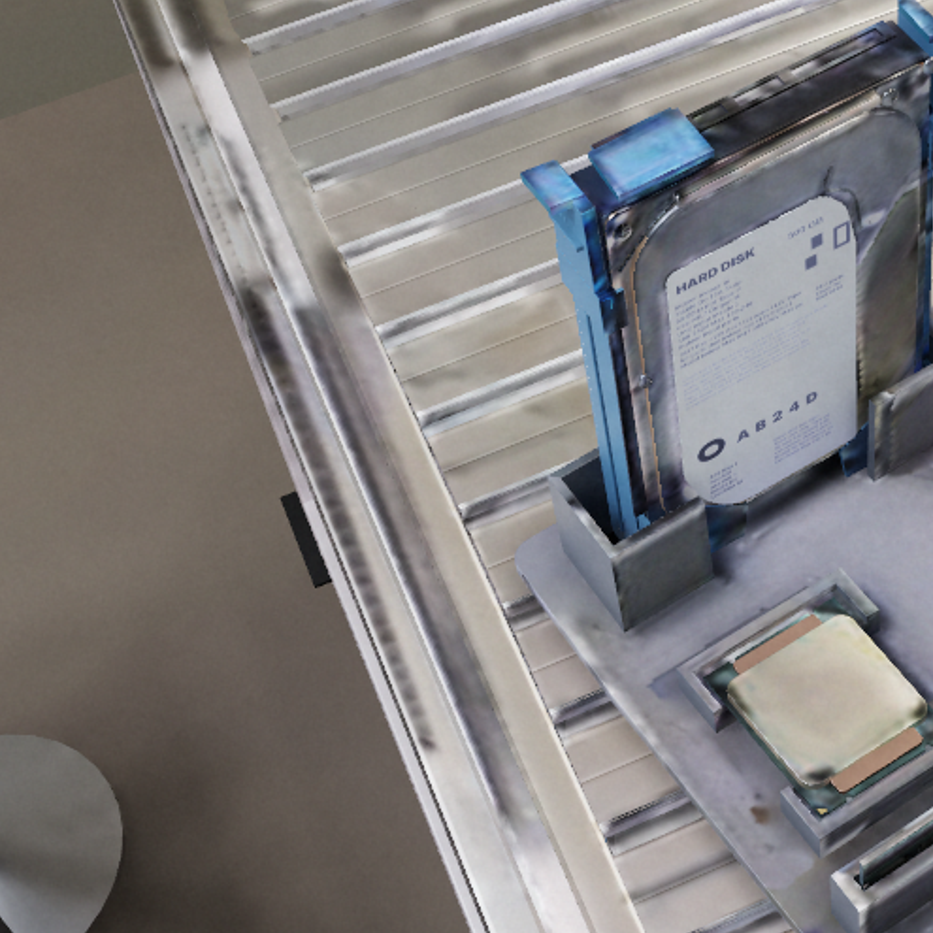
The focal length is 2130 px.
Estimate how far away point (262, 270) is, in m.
0.739
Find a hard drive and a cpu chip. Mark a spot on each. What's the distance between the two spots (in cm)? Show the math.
Hard drive: pixel (796, 319), depth ≈ 58.2 cm
Cpu chip: pixel (834, 685), depth ≈ 59.3 cm
Gap across the image ≈ 10.2 cm
Depth gap = 59.3 - 58.2 = 1.1 cm
Straight-line distance = sqrt(gap across the image^2 + depth gap^2) = sqrt(10.2^2 + 1.1^2) = 10.3 cm
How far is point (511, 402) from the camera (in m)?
0.699
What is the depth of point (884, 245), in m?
0.581
